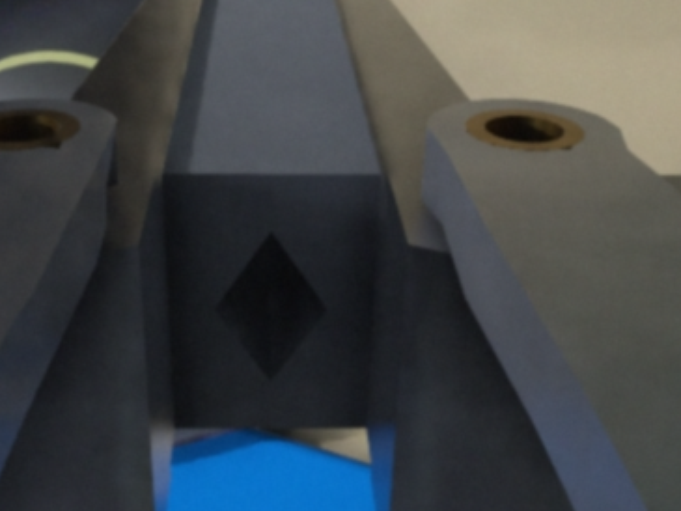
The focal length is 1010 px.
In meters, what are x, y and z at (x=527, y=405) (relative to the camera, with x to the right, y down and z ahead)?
(0.007, 0.005, 0.038)

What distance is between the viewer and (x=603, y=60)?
0.495 feet

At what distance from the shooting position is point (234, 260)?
64mm

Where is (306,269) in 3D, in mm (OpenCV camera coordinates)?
(-2, 1, 65)

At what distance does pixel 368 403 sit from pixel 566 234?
0.031 meters

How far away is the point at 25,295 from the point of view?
0.117 ft

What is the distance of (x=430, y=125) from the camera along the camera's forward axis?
53mm

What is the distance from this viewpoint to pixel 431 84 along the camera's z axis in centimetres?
7.6

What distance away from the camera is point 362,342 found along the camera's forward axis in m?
0.068

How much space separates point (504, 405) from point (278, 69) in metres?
0.038

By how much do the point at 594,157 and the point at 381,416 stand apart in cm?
2.2

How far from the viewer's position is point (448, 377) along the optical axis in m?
0.053

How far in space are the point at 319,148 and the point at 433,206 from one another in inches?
0.61

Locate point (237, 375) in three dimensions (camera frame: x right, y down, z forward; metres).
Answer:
(-0.007, 0.008, 0.069)

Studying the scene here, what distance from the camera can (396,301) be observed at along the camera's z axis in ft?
0.181

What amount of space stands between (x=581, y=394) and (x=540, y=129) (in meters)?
0.025

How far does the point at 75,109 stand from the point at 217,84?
0.025 metres

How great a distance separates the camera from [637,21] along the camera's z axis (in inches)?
5.89
